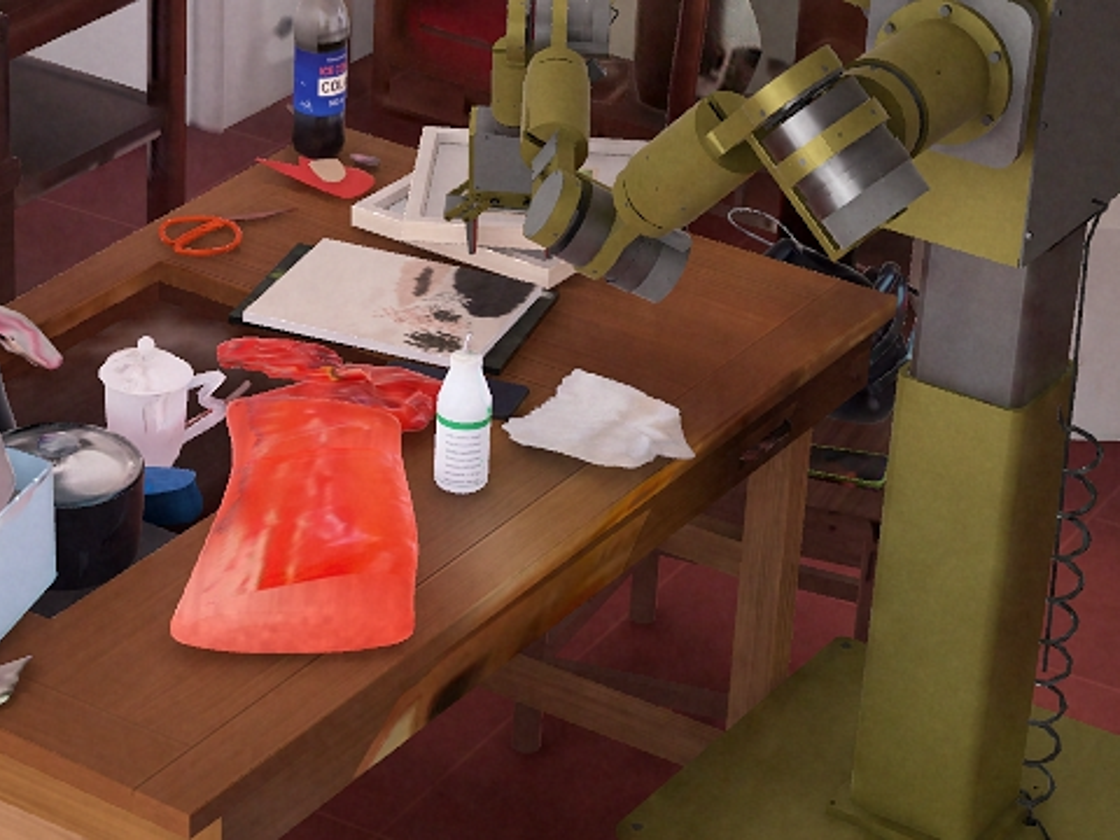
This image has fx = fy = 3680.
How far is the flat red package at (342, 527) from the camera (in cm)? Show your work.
Real size ~ 18.9 cm
Edge pixels: (214, 522), (417, 531)
Size in the image = sqrt((417 - 214)**2 + (531 - 522)**2) = 203 px
Distance = focal length * real size / size in the image = 3680 * 18.9 / 203 = 342.6 cm
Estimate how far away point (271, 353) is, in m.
3.739
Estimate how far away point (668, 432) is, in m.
3.656
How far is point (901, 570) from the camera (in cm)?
375.4
